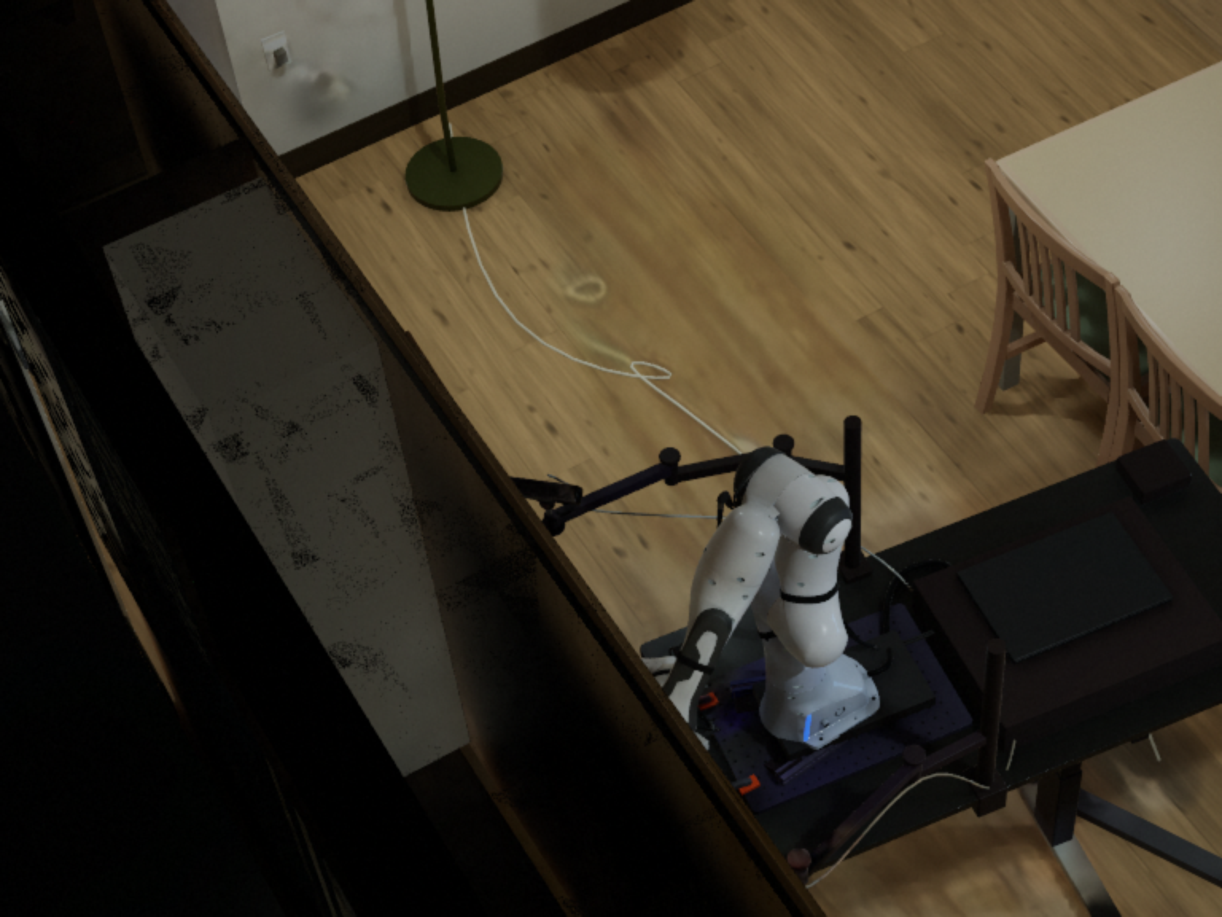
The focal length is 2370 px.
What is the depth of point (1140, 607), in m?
4.473
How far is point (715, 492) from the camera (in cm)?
596.1
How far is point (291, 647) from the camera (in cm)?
297.9
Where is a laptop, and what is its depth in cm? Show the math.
Location: (1036, 581)
Endpoints: (983, 619), (1143, 555)
Apparent size = sqrt((1143 - 983)**2 + (619 - 555)**2) = 172 px
True size ~ 34.4 cm
Distance = focal length * true size / apparent size = 2370 * 34.4 / 172 = 474.0 cm
